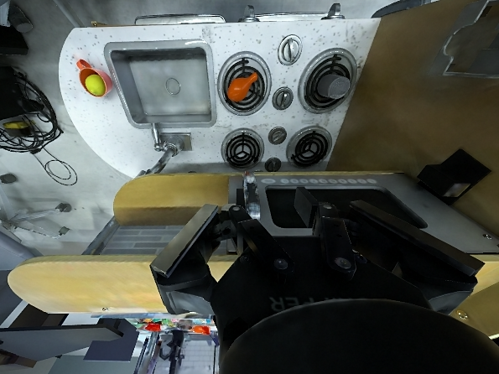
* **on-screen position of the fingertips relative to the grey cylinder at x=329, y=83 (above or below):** Below
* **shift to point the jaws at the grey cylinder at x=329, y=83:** 16 centimetres to the right; 12 centimetres up
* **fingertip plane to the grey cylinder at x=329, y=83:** 30 centimetres
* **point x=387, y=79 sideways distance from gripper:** 27 centimetres to the right
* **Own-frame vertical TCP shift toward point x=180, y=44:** Up
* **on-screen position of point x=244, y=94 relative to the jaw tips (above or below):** Above
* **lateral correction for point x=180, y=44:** 16 centimetres to the left
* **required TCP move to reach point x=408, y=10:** 27 centimetres to the right; 22 centimetres up; 29 centimetres forward
